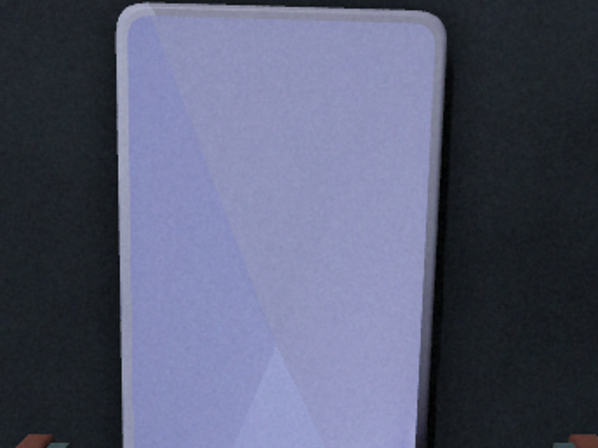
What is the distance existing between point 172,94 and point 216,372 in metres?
0.064

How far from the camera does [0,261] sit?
0.197m

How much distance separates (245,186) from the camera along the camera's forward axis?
182mm

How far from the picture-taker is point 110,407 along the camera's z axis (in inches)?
7.98

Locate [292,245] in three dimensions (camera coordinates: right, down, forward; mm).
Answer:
(-1, 5, 184)

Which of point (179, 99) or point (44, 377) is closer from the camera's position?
point (179, 99)

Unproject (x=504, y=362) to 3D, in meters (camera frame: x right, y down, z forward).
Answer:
(0.050, 0.034, 0.198)

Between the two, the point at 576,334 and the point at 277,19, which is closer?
the point at 277,19

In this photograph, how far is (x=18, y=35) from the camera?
0.187 metres

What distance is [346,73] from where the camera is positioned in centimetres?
17.7

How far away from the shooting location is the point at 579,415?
0.200 meters

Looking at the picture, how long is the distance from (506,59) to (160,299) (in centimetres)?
9.6

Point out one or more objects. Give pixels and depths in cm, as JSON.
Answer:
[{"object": "phone", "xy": [223, 209], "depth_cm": 18.3}]

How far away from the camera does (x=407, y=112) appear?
178 mm

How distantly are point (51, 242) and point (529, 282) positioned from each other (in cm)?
11.4

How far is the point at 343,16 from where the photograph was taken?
0.574 feet

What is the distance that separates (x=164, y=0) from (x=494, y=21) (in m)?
0.075
